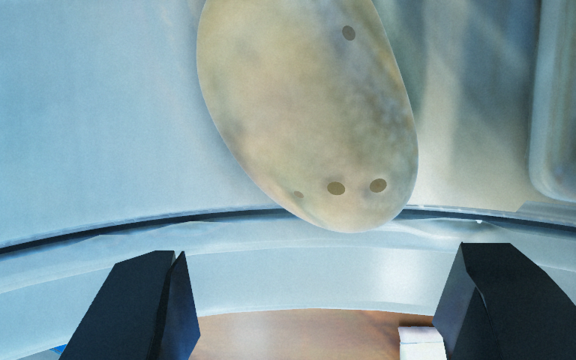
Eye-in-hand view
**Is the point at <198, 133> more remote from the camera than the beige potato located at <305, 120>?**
Yes

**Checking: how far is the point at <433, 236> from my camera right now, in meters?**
~0.147 meters

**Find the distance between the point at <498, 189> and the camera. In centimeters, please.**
~13.8 centimeters

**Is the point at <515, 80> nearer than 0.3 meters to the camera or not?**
Yes

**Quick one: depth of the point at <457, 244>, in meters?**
~0.146 meters

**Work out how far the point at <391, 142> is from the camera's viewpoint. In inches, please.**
~4.5 inches

